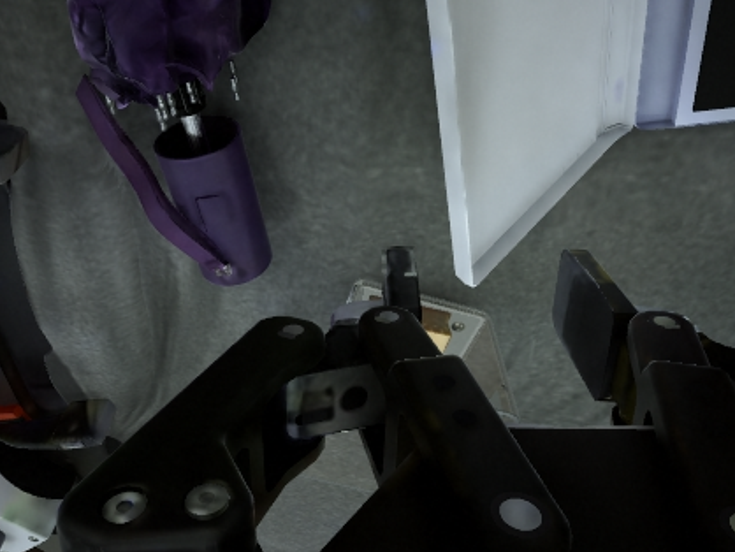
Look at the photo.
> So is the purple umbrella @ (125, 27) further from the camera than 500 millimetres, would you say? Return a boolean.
false
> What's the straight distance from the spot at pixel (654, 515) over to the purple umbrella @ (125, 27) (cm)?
I'd say 21.6 centimetres.
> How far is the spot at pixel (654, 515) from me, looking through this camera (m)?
The camera is 0.083 metres from the spot at pixel (654, 515).
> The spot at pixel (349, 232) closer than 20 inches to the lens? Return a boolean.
true
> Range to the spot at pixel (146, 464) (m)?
That's 0.086 metres.
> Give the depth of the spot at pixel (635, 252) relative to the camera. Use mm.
I'd say 341 millimetres.
